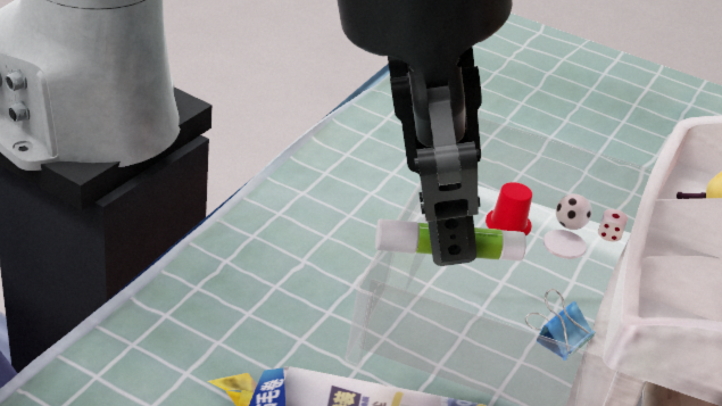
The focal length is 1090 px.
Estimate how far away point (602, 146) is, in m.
1.071
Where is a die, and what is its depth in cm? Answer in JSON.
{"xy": [611, 222], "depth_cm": 72.2}
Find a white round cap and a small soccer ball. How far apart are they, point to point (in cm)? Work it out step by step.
White round cap: at (566, 240), depth ≈ 72.3 cm
Small soccer ball: at (574, 208), depth ≈ 72.1 cm
Offset in the image plane ≈ 2.2 cm
Depth offset = 72.3 − 72.1 = 0.2 cm
Straight-line distance = √(offset in the image plane² + depth offset²) = √(2.2² + 0.2²) = 2.2 cm
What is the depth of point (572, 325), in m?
0.647
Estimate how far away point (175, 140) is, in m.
0.982
